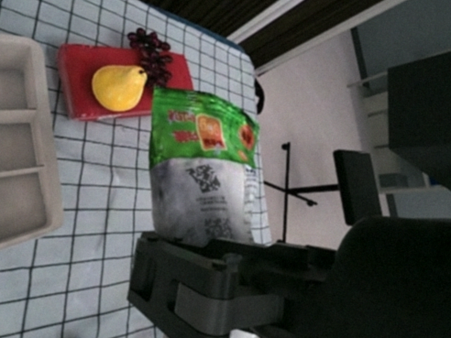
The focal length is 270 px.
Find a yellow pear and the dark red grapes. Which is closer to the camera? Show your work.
Yellow pear: pixel (117, 92), depth ≈ 39.0 cm
Dark red grapes: pixel (152, 69), depth ≈ 47.6 cm
Compare the depths: 39.0 < 47.6
Answer: yellow pear
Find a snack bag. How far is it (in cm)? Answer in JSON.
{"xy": [194, 131], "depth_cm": 19.4}
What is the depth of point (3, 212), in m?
0.220
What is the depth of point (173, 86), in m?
0.538
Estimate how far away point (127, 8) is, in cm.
56.5
